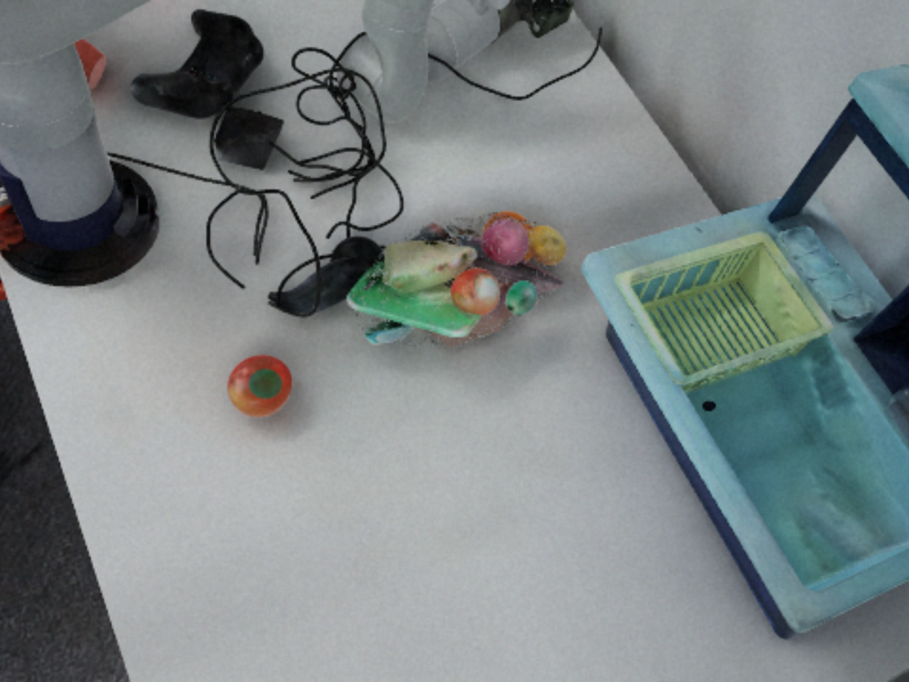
Does the red tomato at x=252, y=394 surpass 5.9 inches in width? Write 1 for yes and 0 for no. 0
Does the toy dish rack at x=792, y=323 fit in 8.3 inches of space side to side? Write 1 for yes and 0 for no. 1
Distance between the blue toy sink at x=868, y=506 and the black game controller at x=211, y=71 please My estimate is 32.8 inches.
Which is farther from the spot the photo was taken from, the small black box at x=235, y=137 or the red tomato at x=252, y=394? The small black box is the more distant one.
